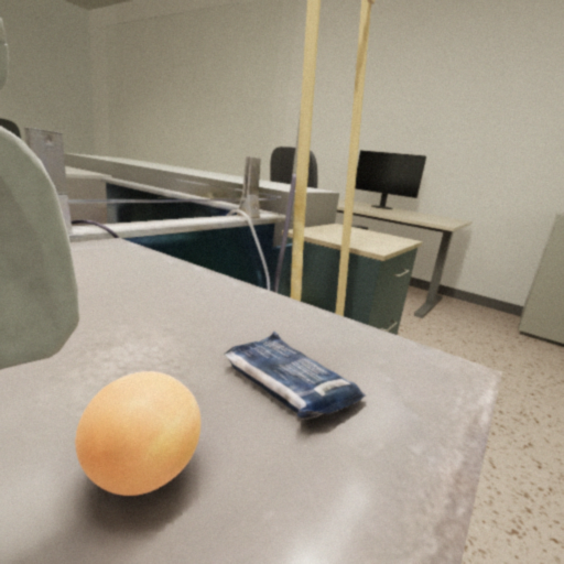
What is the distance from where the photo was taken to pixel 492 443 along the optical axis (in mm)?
1541

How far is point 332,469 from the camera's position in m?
0.211

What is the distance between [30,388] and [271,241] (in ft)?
3.331

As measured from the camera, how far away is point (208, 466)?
0.203 metres

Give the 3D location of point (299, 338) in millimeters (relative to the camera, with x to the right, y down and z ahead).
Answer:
(17, 57, 364)

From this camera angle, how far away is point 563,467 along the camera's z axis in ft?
4.763

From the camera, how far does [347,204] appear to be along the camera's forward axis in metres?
1.123

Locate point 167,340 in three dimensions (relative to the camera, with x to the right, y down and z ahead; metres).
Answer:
(-0.103, 0.053, 0.330)

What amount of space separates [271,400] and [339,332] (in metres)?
0.147

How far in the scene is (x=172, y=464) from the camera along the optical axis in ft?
0.548

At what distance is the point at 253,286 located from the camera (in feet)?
1.626

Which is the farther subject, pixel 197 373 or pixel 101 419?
pixel 197 373

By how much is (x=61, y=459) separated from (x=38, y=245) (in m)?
0.149

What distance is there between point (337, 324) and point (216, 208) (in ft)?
3.386

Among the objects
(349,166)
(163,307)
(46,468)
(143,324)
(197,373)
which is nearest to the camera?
(46,468)

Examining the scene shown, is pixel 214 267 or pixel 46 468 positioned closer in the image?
pixel 46 468

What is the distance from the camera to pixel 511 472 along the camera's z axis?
1.396m
